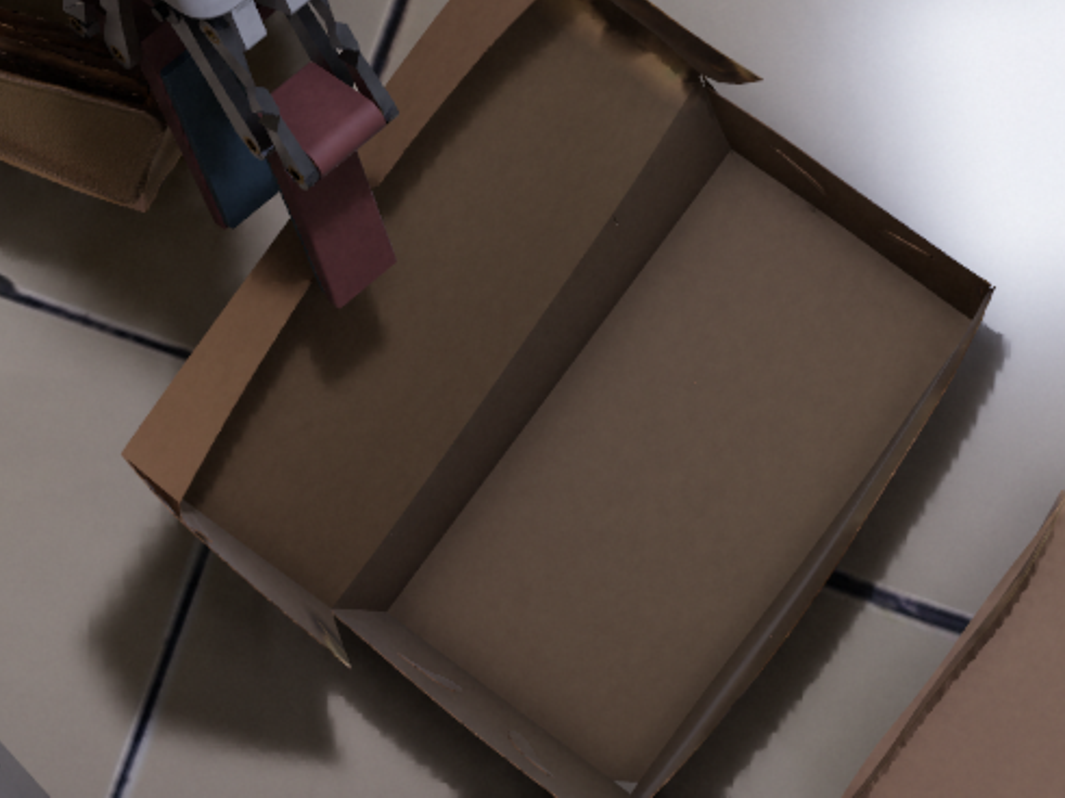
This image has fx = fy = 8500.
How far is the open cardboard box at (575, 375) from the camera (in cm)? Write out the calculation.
Actual size ≈ 17.9 cm
Endpoints: (377, 650), (759, 121)
Size in pixels = √((759 - 377)² + (650 - 121)²) = 653 px
Depth = focal length · actual size / size in pixels = 8500 · 17.9 / 653 = 233.0 cm
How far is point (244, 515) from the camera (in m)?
2.265
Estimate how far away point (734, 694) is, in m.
2.289
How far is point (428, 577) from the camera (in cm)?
234.4
